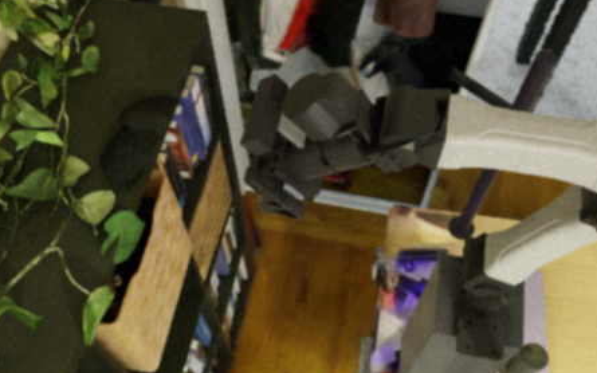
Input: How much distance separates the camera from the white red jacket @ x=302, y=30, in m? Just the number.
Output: 1.95
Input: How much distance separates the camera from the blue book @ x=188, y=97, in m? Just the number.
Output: 1.36
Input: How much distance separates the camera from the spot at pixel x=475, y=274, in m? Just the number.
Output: 0.85
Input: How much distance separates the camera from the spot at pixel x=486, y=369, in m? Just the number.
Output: 1.08
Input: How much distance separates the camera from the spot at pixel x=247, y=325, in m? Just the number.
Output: 2.47
